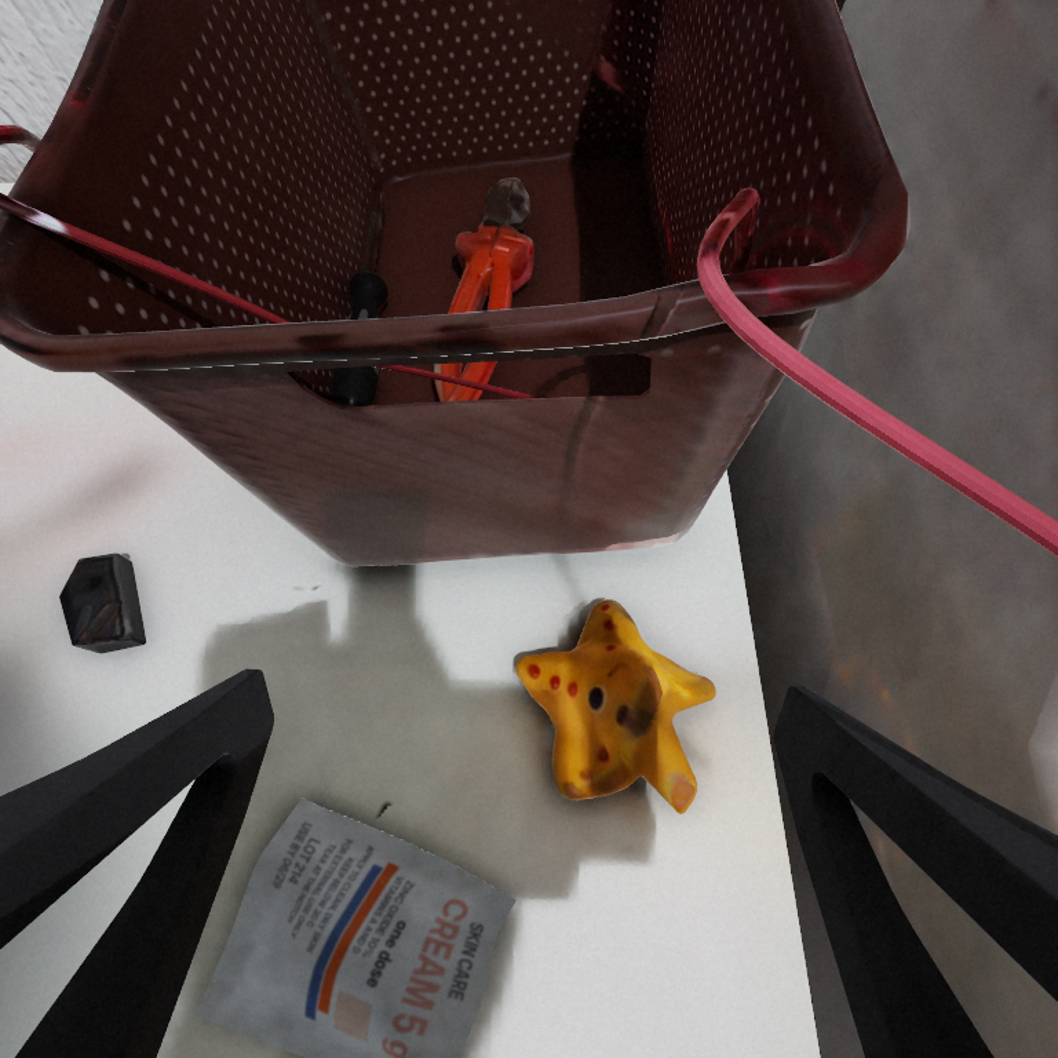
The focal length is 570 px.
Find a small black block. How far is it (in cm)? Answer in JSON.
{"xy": [87, 595], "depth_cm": 22.1}
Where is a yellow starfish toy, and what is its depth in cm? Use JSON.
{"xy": [594, 693], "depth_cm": 19.2}
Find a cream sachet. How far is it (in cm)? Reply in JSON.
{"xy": [332, 951], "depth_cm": 17.4}
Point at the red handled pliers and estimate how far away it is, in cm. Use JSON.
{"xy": [510, 261], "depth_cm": 27.3}
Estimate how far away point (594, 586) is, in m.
0.237
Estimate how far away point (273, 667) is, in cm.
22.0
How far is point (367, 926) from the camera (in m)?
0.178
